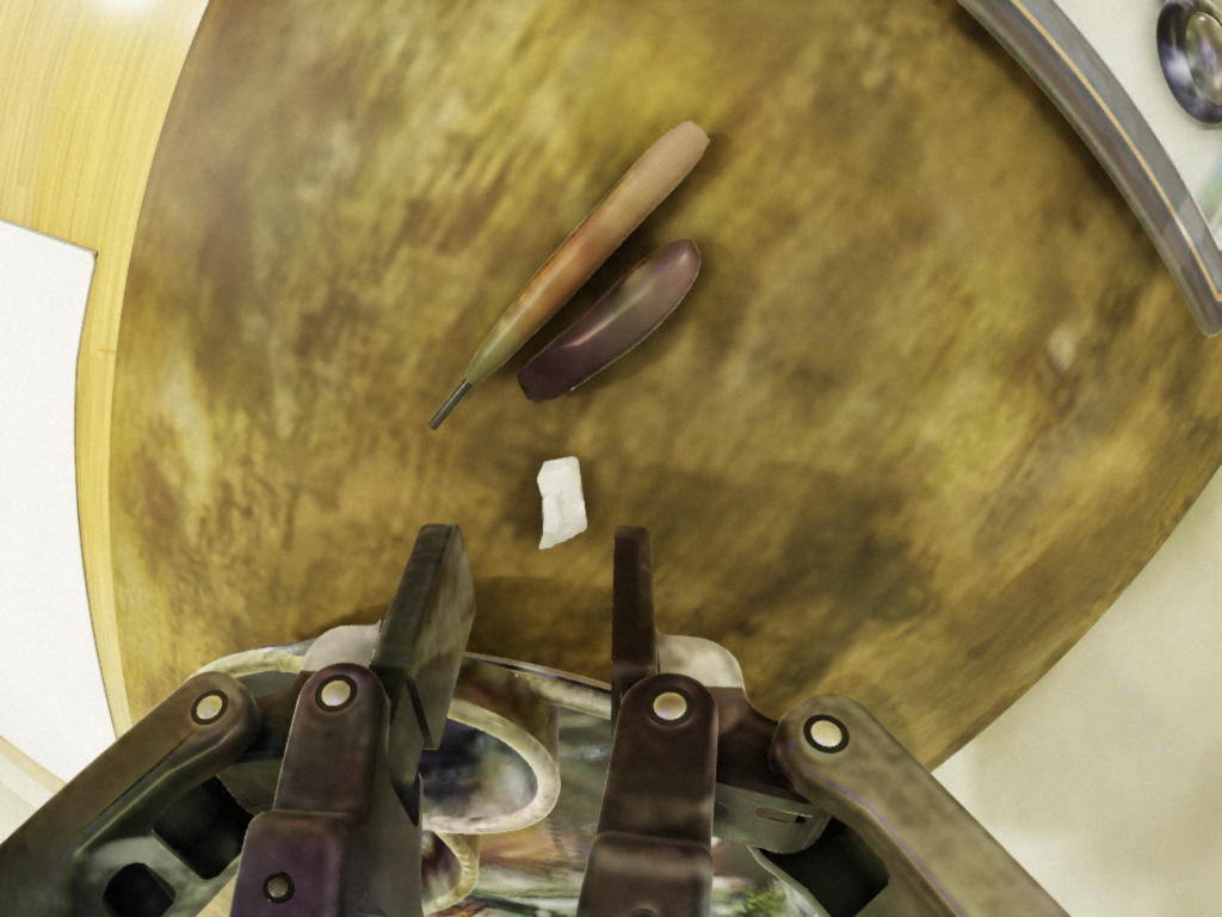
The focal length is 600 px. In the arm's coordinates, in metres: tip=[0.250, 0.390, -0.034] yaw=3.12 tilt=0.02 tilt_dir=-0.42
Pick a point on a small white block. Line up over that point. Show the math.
Small white block: at (555, 478)
Where the gripper would land: (554, 481)
Gap right in the picture ~ 0.000 m
Gap up in the picture ~ 0.001 m
Picture right, in the arm's axes = (cos(yaw), sin(yaw)) = (cos(3.12), sin(3.12)) = (-1.000, 0.022)
Picture up, in the arm's axes = (-sin(yaw), cos(yaw)) = (-0.022, -1.000)
Move = gap right * picture right + gap up * picture up = 0.000 * (-1.000, 0.022) + 0.001 * (-0.022, -1.000) = (0.000, -0.001) m
New position = tip + move = (0.250, 0.390) + (0.000, -0.001) = (0.250, 0.389) m
Length of the move = sqrt(0.000**2 + (-0.001)**2) = 0.001 m
Lined up to begin with (within 0.02 m)? 0.001 < 0.02, so yes
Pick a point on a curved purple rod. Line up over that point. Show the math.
Curved purple rod: at (642, 296)
Where the gripper would land: (554, 481)
Gap right in the picture ~ 0.019 m
Gap up in the picture ~ 0.046 m
Picture right, in the arm's axes = (cos(yaw), sin(yaw)) = (cos(3.12), sin(3.12)) = (-1.000, 0.022)
Picture up, in the arm's axes = (-sin(yaw), cos(yaw)) = (-0.022, -1.000)
Move = gap right * picture right + gap up * picture up = 0.019 * (-1.000, 0.022) + 0.046 * (-0.022, -1.000) = (-0.020, -0.046) m
New position = tip + move = (0.250, 0.390) + (-0.020, -0.046) = (0.230, 0.344) m
Length of the move = sqrt((-0.020)**2 + (-0.046)**2) = 0.050 m
Lined up to begin with (within 0.02 m)? 0.050 >= 0.02, so no
